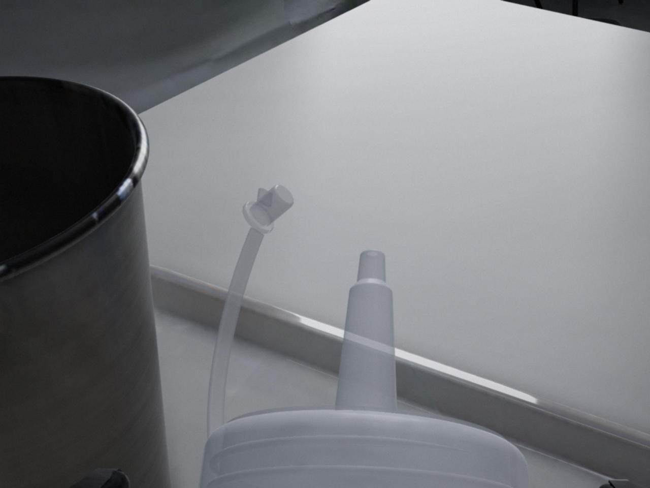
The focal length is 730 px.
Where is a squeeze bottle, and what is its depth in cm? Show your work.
Pixel: (276, 203)
Endpoints: (208, 395), (274, 185)
Size in pixels = √((274 - 208)² + (395 - 185)²) = 220 px
Actual size ≈ 5.0 cm
Depth = focal length · actual size / size in pixels = 730 · 5.0 / 220 = 16.6 cm
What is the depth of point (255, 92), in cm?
46.4
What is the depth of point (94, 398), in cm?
16.0
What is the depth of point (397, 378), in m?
0.26
